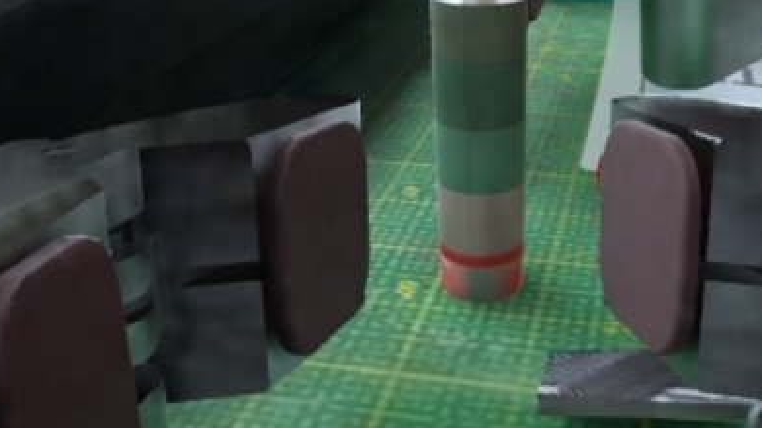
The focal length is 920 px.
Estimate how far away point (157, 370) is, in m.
0.107
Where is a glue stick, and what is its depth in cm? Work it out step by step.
Position in the image: (485, 192)
Edge pixels: (434, 103), (525, 103)
Size in pixels = 525 − 434 = 91 px
Physical size ≈ 1.9 cm
Depth = focal length × physical size ÷ size in pixels = 920 × 1.9 ÷ 91 = 19.2 cm
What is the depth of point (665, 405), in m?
0.157
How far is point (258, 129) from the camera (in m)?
0.111
